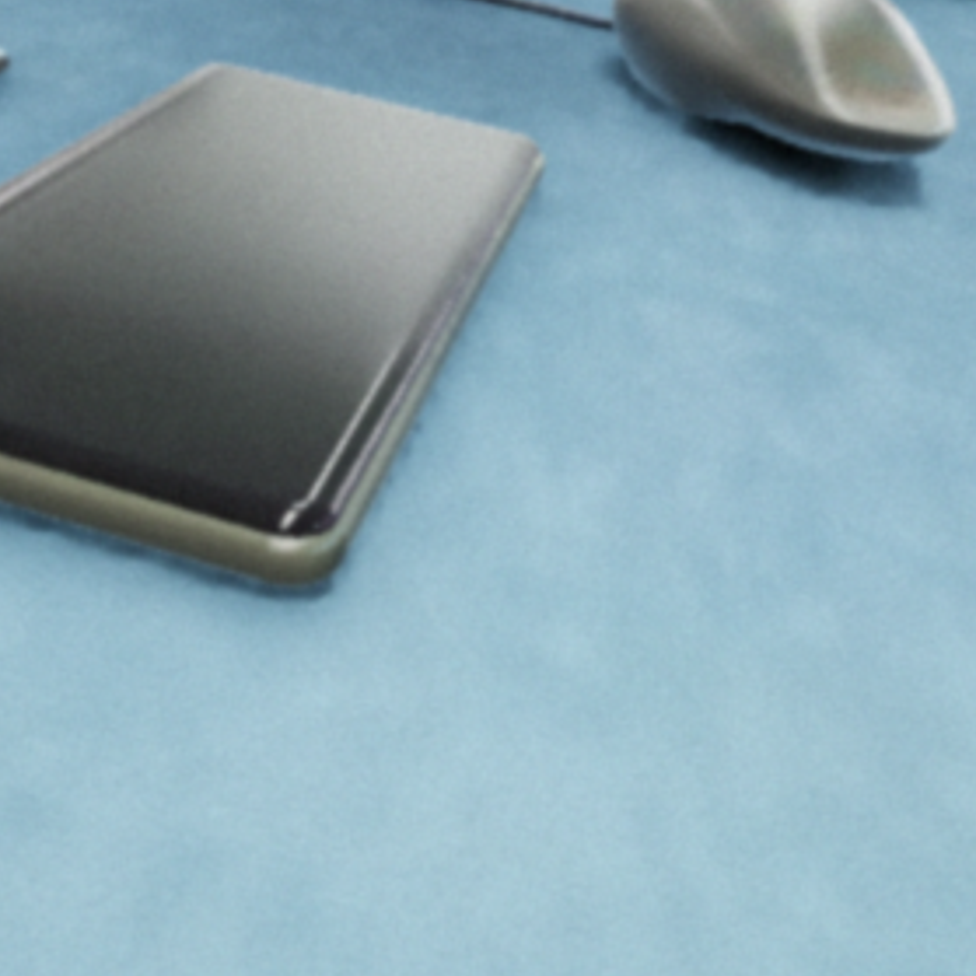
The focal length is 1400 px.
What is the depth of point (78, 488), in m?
0.153
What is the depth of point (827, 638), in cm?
16.5
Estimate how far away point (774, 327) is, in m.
0.243
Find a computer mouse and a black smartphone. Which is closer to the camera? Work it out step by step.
Computer mouse: pixel (711, 19), depth ~ 32.7 cm
Black smartphone: pixel (166, 358), depth ~ 17.5 cm
Depths: 17.5 < 32.7
Answer: black smartphone
